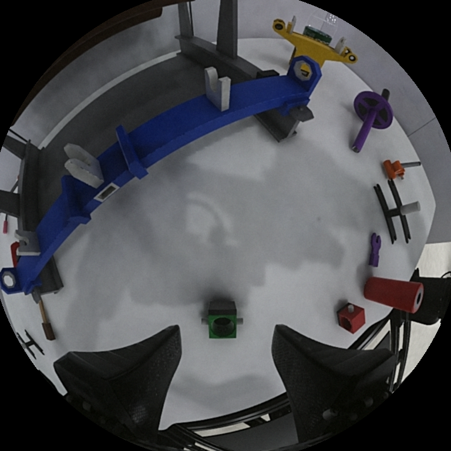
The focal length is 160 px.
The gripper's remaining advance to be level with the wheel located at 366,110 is 39 millimetres.
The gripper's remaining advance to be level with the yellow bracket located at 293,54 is 39 millimetres.
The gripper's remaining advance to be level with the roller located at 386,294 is 16 millimetres.
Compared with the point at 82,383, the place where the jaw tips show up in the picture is higher.
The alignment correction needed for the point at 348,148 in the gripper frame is 165 millimetres right and 178 millimetres up.
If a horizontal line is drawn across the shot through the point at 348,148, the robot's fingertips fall below it.
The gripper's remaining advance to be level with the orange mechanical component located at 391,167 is 47 millimetres.
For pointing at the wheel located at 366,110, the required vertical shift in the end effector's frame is up.
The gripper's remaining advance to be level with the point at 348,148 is 62 millimetres.
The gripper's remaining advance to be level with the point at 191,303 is 50 millimetres.
